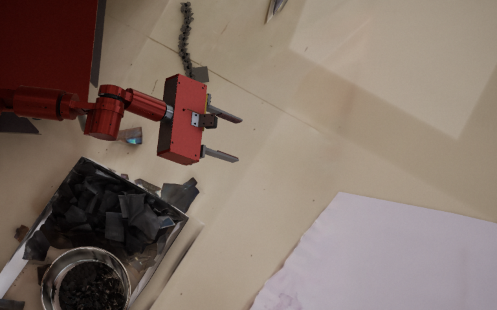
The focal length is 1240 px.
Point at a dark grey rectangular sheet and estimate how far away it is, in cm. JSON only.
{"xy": [116, 232], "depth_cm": 291.5}
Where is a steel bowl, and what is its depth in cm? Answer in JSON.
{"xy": [70, 256], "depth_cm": 291.3}
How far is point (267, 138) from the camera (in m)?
3.058
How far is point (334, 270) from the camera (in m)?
2.938
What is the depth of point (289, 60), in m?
3.134
